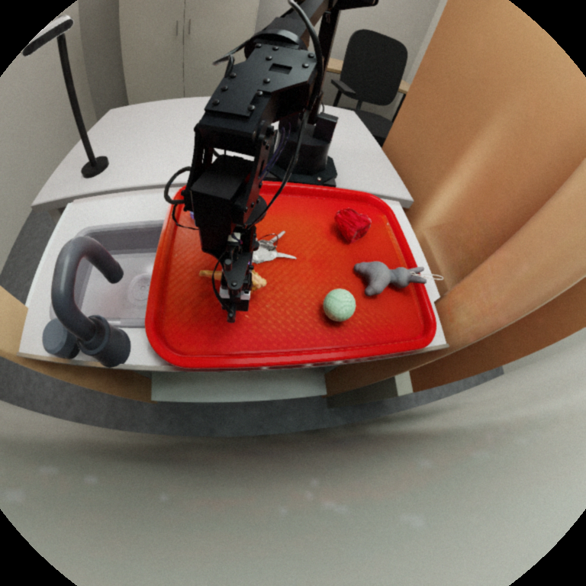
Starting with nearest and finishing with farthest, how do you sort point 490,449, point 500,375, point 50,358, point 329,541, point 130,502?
point 329,541 → point 130,502 → point 490,449 → point 50,358 → point 500,375

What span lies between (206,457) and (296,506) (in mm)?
325

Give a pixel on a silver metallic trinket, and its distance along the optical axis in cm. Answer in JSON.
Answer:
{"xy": [268, 247], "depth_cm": 35.6}

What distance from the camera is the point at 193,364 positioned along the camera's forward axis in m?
0.248

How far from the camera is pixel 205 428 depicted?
0.842 meters

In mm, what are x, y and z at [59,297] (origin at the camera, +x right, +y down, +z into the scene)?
(-204, 4, 151)

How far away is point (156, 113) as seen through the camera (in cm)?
53.7

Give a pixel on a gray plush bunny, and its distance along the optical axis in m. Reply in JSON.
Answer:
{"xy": [374, 271], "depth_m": 0.341}

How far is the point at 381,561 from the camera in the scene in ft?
0.205

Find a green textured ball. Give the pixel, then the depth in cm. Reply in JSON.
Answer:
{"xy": [338, 310], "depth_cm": 29.4}

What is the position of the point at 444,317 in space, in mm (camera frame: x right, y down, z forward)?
(245, 39, 354)

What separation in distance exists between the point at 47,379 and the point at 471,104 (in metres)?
1.735

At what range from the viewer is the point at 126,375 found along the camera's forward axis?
0.613 metres

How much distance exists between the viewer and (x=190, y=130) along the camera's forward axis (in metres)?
0.495

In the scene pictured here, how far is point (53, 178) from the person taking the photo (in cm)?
36.4

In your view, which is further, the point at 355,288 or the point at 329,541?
the point at 355,288

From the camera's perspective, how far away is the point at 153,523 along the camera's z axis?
10.1 cm

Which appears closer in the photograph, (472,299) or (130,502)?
(130,502)

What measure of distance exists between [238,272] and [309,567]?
0.214 meters

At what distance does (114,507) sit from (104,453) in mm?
289
